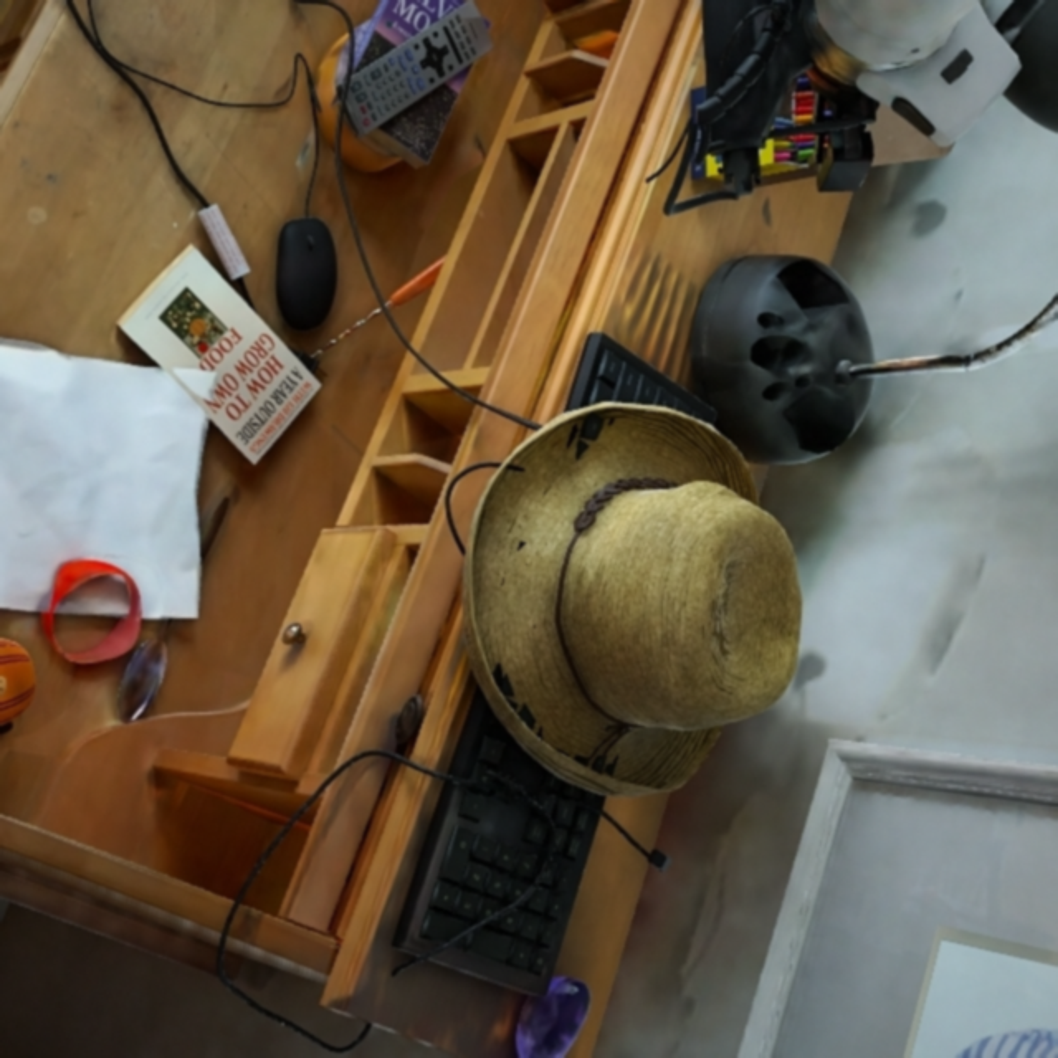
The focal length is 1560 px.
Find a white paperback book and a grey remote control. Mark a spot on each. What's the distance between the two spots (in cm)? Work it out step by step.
White paperback book: at (187, 329), depth ≈ 136.4 cm
Grey remote control: at (457, 30), depth ≈ 147.7 cm
Difference in the image plane ≈ 37.7 cm
Depth difference = 147.7 − 136.4 = 11.3 cm
Distance = √(difference in the image plane² + depth difference²) = √(37.7² + 11.3²) = 39.4 cm
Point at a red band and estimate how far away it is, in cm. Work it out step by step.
Pixel: (124, 637)
Edge pixels: (91, 560), (91, 662)
Apparent span = 662 − 560 = 102 px
Real span ≈ 8.6 cm
Distance from the camera = focal length × real span ÷ apparent span = 1560 × 8.6 ÷ 102 = 131.5 cm
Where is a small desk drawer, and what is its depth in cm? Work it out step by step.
Pixel: (280, 723)
Edge pixels: (261, 774), (360, 527)
Apparent span = √((360 − 261)² + (774 − 527)²) = 266 px
Real span ≈ 21.0 cm
Distance from the camera = focal length × real span ÷ apparent span = 1560 × 21.0 ÷ 266 = 123.2 cm
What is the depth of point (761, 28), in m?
0.913
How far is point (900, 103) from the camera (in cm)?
89.5
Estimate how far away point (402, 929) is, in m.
0.996
